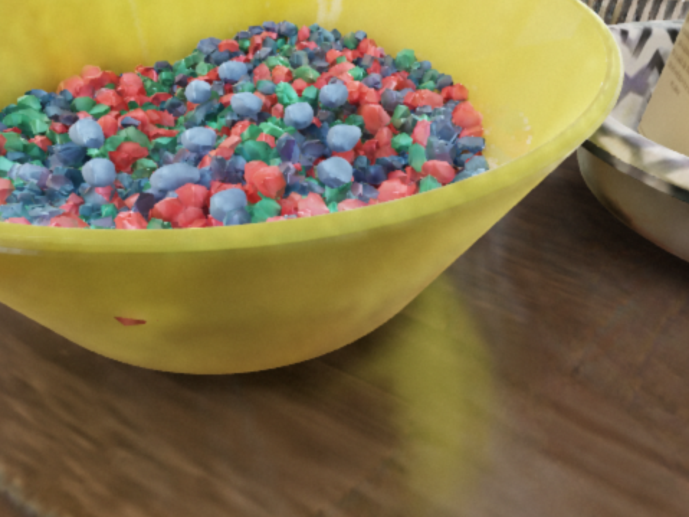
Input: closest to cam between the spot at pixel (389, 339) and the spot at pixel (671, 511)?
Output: The spot at pixel (671, 511).
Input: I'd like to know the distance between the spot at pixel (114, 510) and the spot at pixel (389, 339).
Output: 72mm.
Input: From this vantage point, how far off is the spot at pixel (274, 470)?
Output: 111mm.
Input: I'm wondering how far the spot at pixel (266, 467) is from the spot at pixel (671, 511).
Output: 79mm.
